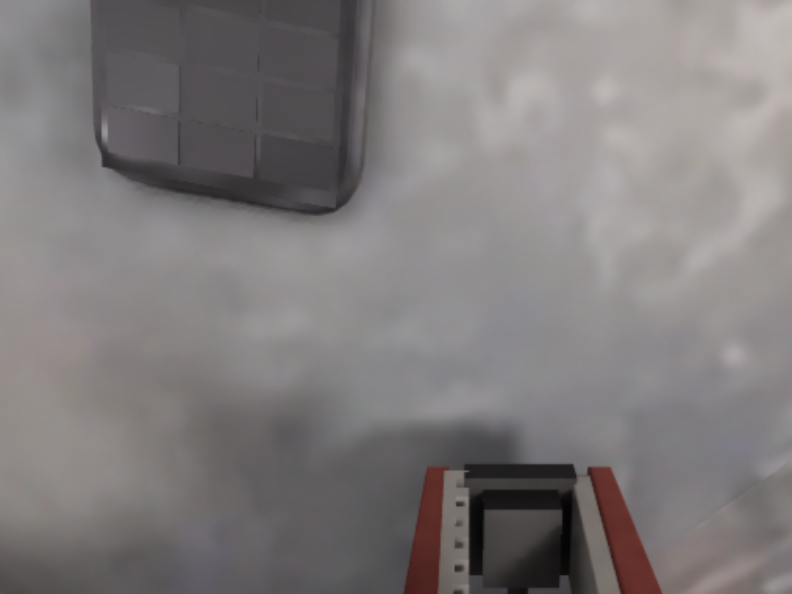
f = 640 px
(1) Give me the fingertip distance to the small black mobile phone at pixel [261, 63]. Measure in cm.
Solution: 8.8 centimetres.
